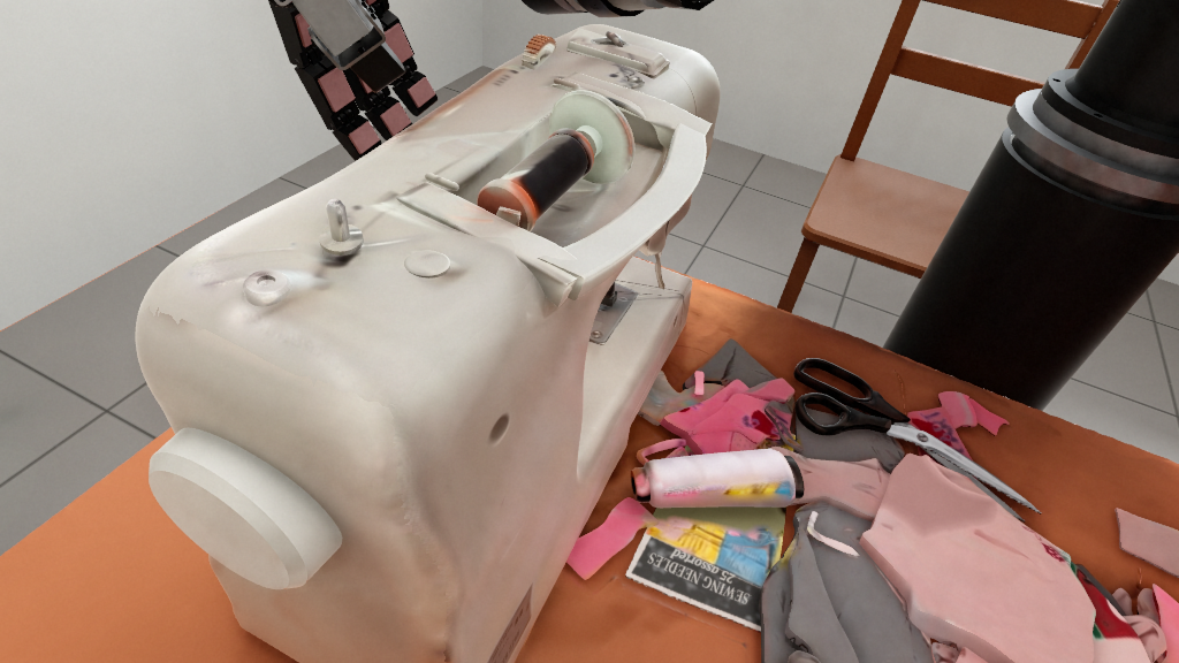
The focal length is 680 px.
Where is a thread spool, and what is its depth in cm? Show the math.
Position in the image: (541, 166)
Edge pixels: (521, 161), (558, 199)
Size in the image = sqrt((558 - 521)**2 + (199 - 161)**2) = 53 px
True size ~ 2.1 cm
Distance = focal length * true size / size in the image = 680 * 2.1 / 53 = 26.9 cm
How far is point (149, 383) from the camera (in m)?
0.217
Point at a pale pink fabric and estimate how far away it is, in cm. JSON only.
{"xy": [1140, 538], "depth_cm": 51.6}
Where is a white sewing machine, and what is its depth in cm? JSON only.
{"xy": [409, 474], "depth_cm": 20.4}
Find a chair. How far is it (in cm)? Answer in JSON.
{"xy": [847, 222], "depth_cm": 147.8}
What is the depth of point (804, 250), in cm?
149.9
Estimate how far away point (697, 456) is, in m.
0.487
